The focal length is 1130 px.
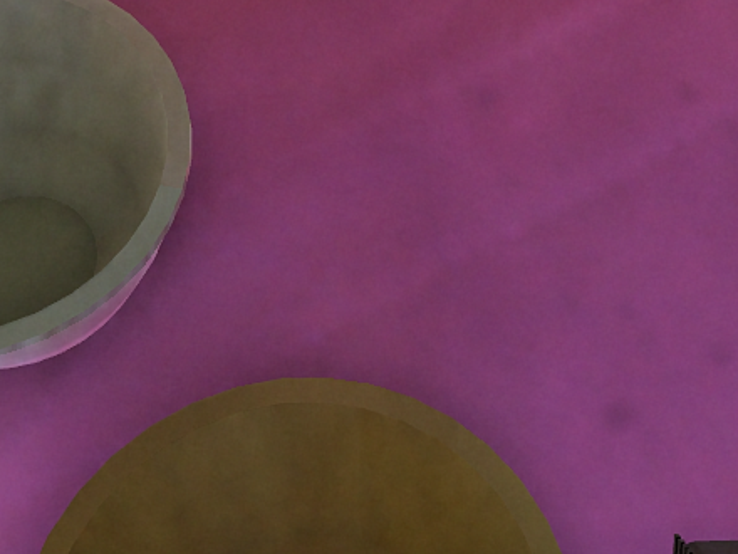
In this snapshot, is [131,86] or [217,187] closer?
[131,86]

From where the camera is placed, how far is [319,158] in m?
0.189

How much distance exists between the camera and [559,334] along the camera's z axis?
0.571ft

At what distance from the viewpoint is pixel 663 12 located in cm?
20.4

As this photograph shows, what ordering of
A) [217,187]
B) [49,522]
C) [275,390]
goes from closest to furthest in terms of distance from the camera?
[275,390] → [49,522] → [217,187]

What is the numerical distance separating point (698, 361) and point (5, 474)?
10.4cm

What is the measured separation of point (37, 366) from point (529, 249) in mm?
78

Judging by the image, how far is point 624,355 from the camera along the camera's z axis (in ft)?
0.566

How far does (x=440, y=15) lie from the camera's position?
0.203m

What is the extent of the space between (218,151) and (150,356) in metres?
0.038

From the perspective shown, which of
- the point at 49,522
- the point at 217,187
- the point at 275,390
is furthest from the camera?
the point at 217,187

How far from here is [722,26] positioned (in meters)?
0.203

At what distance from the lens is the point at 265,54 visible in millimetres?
199

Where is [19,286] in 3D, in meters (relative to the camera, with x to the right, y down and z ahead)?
(-0.053, 0.001, 0.173)

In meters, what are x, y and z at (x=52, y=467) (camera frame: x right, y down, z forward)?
(-0.046, 0.028, 0.163)

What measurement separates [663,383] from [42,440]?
0.092 meters

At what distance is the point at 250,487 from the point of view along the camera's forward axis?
5.61 inches

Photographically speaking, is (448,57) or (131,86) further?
(448,57)

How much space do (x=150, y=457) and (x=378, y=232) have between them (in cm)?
6.6

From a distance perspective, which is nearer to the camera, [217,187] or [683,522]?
[683,522]

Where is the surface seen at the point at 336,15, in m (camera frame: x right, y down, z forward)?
(-0.006, -0.046, 0.203)

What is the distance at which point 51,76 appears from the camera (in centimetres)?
17.2

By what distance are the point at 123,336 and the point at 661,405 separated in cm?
8.2
